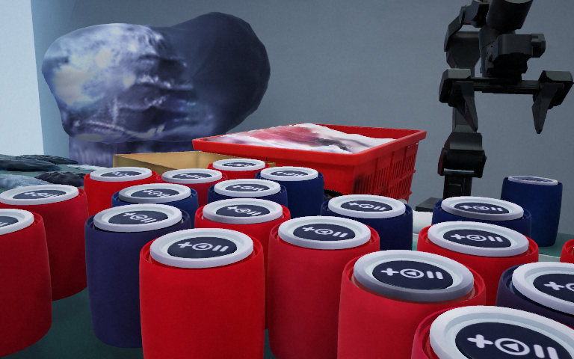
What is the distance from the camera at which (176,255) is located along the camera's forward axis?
327 mm

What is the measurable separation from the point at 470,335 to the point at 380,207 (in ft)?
0.756

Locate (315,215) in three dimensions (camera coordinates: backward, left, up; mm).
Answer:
(-585, -33, -42)

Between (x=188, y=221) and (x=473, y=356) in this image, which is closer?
(x=473, y=356)

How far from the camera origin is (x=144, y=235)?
37.5 centimetres

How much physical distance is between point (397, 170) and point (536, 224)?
65.0 centimetres

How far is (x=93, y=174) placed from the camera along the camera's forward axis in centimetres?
57.5

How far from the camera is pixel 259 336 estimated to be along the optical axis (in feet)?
1.117

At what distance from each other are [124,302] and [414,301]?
0.746 ft

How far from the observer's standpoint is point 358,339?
11.08 inches

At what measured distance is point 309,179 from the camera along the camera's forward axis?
0.581m

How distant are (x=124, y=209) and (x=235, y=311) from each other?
6.74 inches

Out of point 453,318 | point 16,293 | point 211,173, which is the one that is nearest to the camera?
point 453,318

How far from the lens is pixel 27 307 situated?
15.14 inches

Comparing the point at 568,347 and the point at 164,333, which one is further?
the point at 164,333

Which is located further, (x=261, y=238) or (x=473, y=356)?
(x=261, y=238)

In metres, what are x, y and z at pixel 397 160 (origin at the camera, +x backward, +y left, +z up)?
(-1.356, -0.303, 0.052)

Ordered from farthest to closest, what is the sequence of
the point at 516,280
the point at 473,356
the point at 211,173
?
1. the point at 211,173
2. the point at 516,280
3. the point at 473,356

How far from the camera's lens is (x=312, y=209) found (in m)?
0.580

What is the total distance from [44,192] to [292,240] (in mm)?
287

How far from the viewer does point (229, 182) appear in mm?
547

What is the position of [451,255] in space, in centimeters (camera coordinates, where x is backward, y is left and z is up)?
(-34.0, -11.4, -5.2)

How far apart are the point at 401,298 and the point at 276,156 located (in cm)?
85.9
